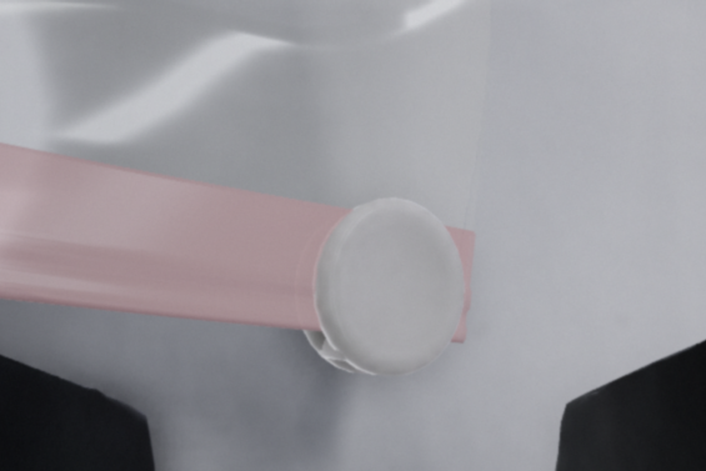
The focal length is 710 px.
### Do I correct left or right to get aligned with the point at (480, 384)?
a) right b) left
a

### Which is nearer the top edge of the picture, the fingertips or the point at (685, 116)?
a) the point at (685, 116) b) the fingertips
a

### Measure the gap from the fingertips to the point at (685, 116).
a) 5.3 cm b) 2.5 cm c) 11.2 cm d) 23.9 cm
c

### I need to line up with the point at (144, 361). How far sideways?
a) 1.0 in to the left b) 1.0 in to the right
a

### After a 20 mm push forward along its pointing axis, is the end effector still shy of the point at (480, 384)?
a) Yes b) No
a

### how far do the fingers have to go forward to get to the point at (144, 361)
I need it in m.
0.015 m

